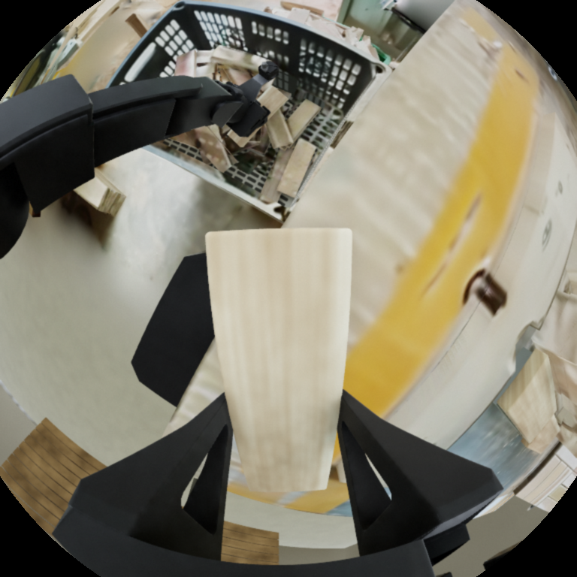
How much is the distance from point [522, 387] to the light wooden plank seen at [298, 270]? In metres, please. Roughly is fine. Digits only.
0.17
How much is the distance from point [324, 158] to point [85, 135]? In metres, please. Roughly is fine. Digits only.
0.31
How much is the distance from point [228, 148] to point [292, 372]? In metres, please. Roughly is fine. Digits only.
0.59
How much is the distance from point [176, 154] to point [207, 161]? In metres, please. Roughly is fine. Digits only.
0.24
